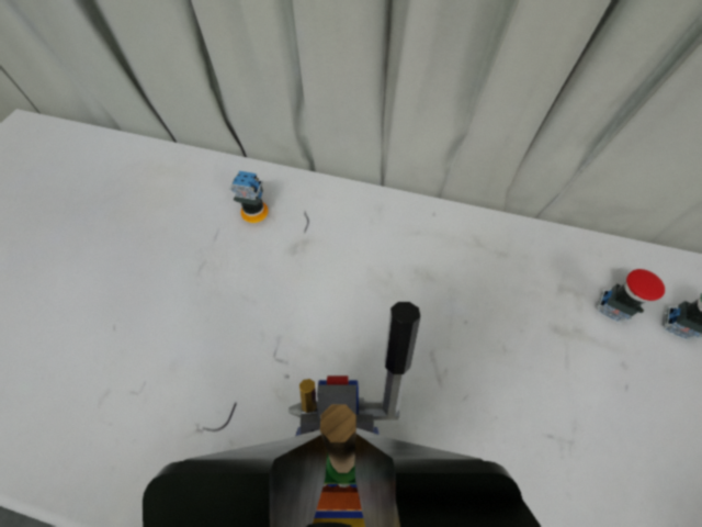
(1) i need the depth for the yellow button @ (249, 190)
Answer in a sentence.
Solution: Its depth is about 52.7 centimetres.
(2) Estimate, in the real 3D scene, the distance from the yellow button @ (249, 190) to the lever @ (398, 367). Tell me briefly.
Solution: Approximately 35.4 centimetres.
(3) Given the red button @ (634, 293) and the pin @ (306, 384), return the one farther from the camera. Answer in a sentence.
Solution: It's the red button.
(4) What's the z-distance of the lever @ (398, 367) from the camera? Answer in a sentence.
Solution: I'd estimate 26.7 centimetres.
(5) Depth of point (213, 371) from the viewer? Tell me briefly.
Solution: About 47.0 centimetres.
(6) Point (569, 402) is how far from the camera? Tell me briefly.
Solution: Estimated at 45.7 centimetres.
(7) From the camera's point of view, how much farther is point (221, 131) than point (218, 443)? Answer in a sentence.
Solution: I'd say 21.3 centimetres.
